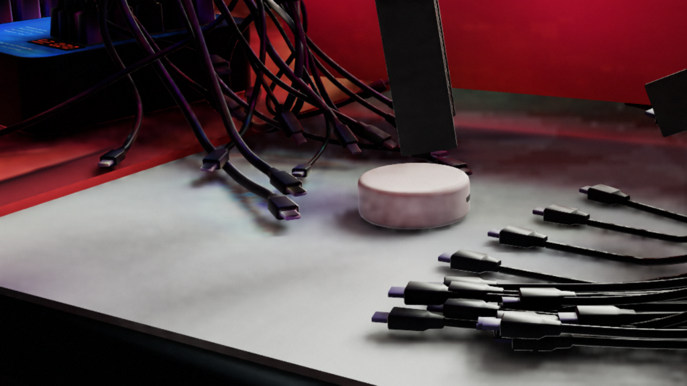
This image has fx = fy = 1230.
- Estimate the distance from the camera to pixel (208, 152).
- 63.3 cm
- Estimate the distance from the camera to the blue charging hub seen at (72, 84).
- 67.3 cm
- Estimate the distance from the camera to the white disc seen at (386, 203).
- 52.4 cm
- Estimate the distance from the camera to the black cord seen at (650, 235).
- 50.3 cm
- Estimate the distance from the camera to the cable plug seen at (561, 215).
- 52.3 cm
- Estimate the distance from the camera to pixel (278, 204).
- 53.6 cm
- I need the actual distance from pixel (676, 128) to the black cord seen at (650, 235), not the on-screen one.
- 4.5 cm
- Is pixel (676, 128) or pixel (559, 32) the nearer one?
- pixel (676, 128)
